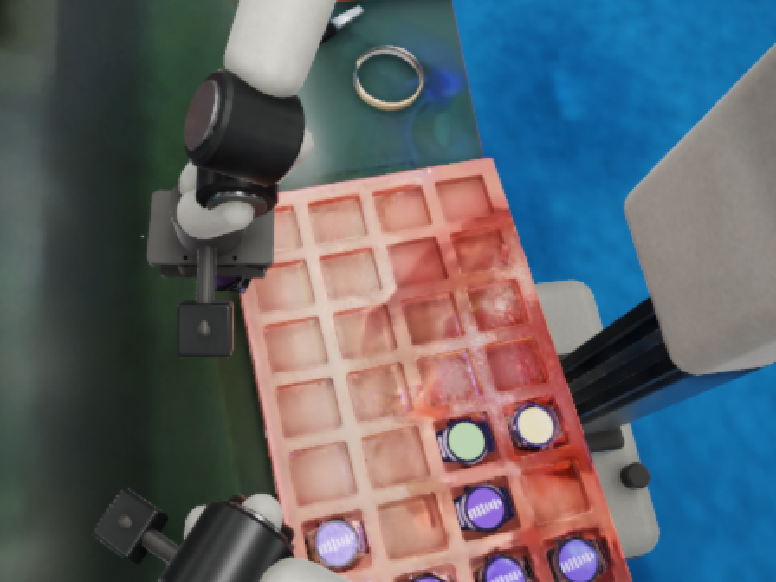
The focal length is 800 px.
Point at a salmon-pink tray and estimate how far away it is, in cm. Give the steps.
Pixel: (447, 324)
Edge pixels: (270, 458), (560, 364)
Size in the image = sqrt((560 - 270)**2 + (458 - 364)**2) = 305 px
Physical size ~ 29.7 cm
Depth = focal length * physical size / size in the image = 800 * 29.7 / 305 = 77.9 cm
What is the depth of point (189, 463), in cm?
75.4
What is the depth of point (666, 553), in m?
1.461
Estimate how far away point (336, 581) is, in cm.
45.0
